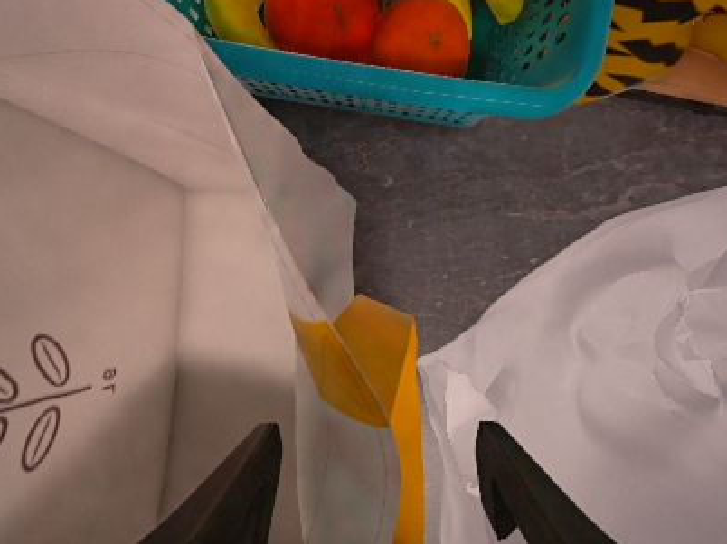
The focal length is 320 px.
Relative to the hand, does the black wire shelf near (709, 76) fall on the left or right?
Right
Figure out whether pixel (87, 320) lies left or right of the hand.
Left
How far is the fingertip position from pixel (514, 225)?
Roughly 235 mm
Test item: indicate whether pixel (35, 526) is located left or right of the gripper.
Left
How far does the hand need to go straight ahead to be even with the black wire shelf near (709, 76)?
Roughly 239 mm
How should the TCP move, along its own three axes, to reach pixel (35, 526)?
Left by 179 mm; down by 104 mm; forward by 24 mm
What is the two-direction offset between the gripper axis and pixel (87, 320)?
Left by 178 mm; down by 24 mm
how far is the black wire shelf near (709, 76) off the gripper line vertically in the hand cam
Up by 116 mm
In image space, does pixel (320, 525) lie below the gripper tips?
Yes
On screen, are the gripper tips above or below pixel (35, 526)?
Above
